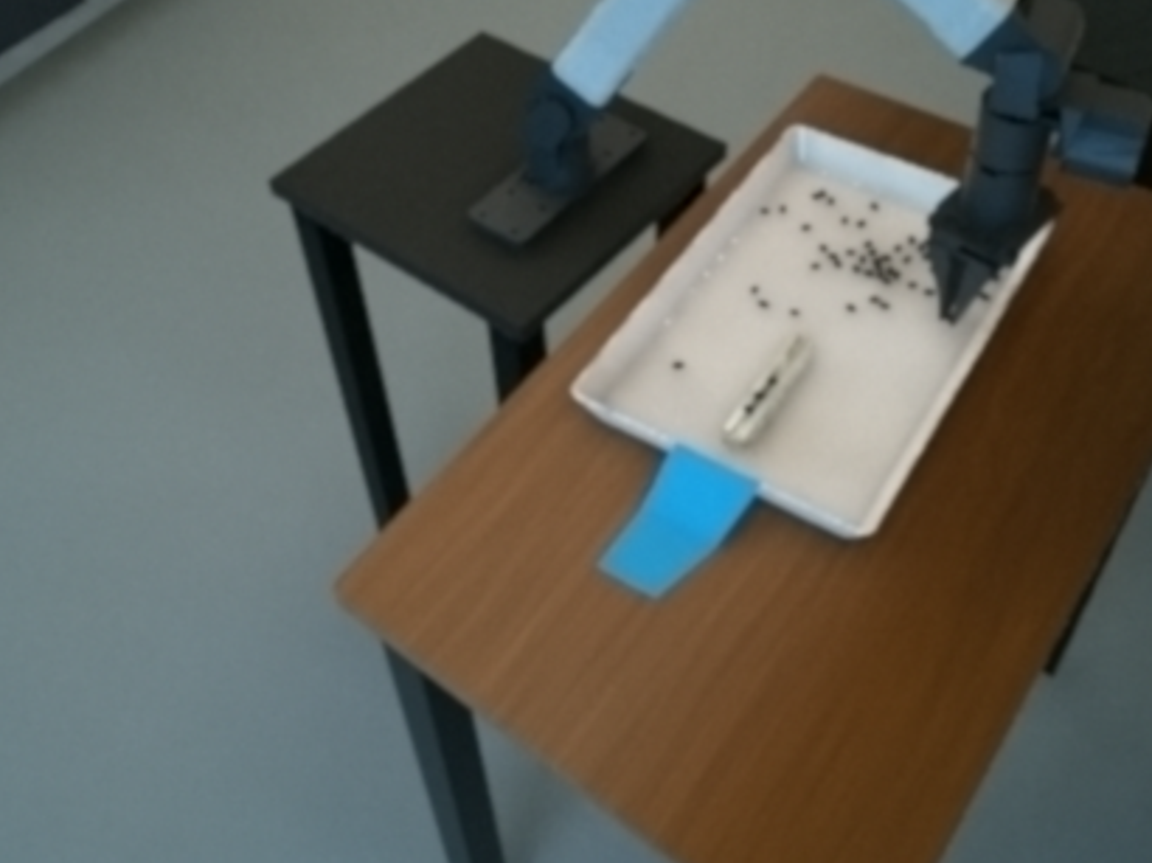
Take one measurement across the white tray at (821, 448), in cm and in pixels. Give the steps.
Real span ≈ 26.0 cm
Endpoints: (694, 243), (952, 394)
Apparent span = √((952 - 694)² + (394 - 243)²) = 299 px
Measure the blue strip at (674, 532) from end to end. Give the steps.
Real span ≈ 11.1 cm
Endpoints: (640, 587), (719, 462)
Apparent span = √((719 - 640)² + (587 - 462)²) = 148 px
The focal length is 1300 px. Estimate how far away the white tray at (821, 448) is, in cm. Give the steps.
Distance from the camera = focal length · real span / apparent span = 1300 · 26.0 / 299 = 113.0 cm
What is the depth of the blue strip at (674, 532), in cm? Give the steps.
Distance from the camera = focal length · real span / apparent span = 1300 · 11.1 / 148 = 97.5 cm
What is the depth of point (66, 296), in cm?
222.5
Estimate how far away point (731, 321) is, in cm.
113.2
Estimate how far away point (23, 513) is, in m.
1.92
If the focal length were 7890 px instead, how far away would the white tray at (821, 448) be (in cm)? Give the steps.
Distance from the camera = focal length · real span / apparent span = 7890 · 26.0 / 299 = 686.1 cm
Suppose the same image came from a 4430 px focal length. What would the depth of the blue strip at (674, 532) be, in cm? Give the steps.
Distance from the camera = focal length · real span / apparent span = 4430 · 11.1 / 148 = 332.2 cm
